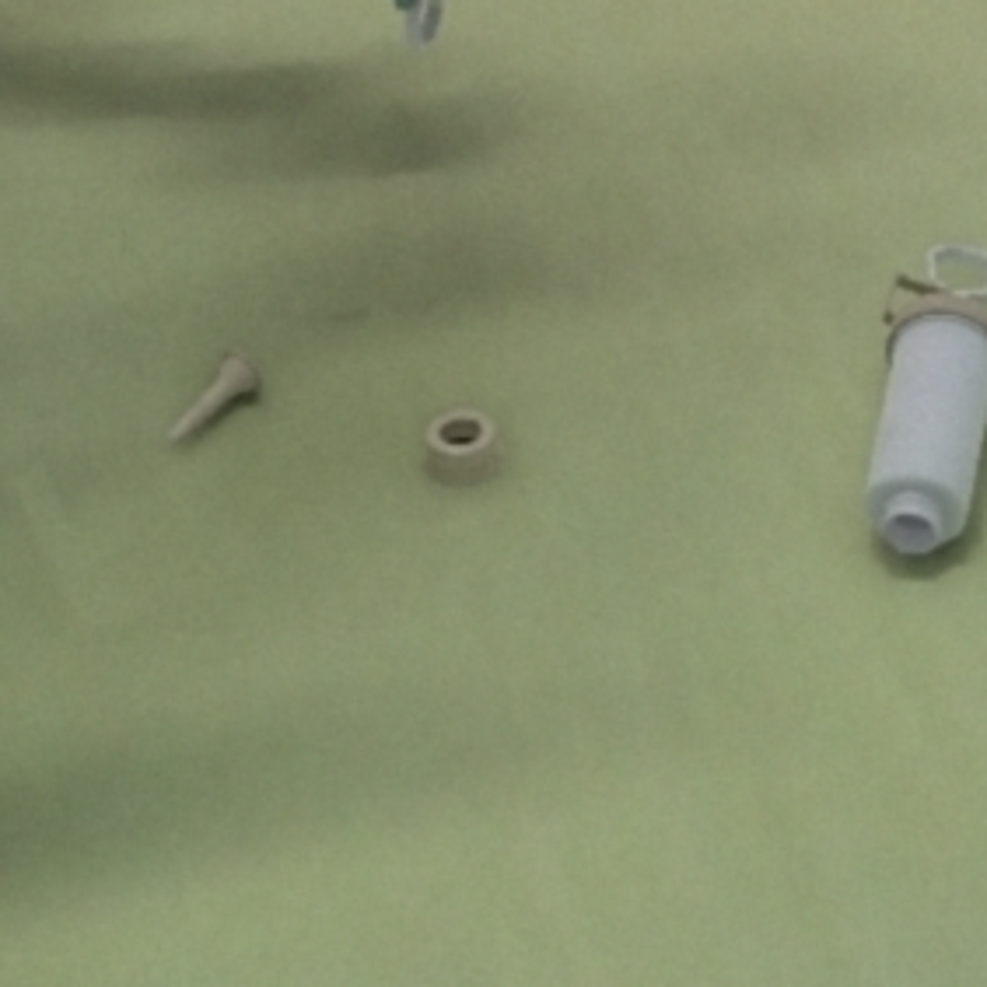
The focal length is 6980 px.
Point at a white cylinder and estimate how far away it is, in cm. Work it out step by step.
Pixel: (929, 467)
Edges: (878, 424), (979, 443)
Size in pixels = √((979 - 878)² + (443 - 424)²) = 103 px
Real size ≈ 4.2 cm
Distance from the camera = focal length × real size / size in pixels = 6980 × 4.2 / 103 = 284.6 cm
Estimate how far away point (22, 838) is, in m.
2.765
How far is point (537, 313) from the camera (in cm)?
301.2
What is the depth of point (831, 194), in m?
3.063
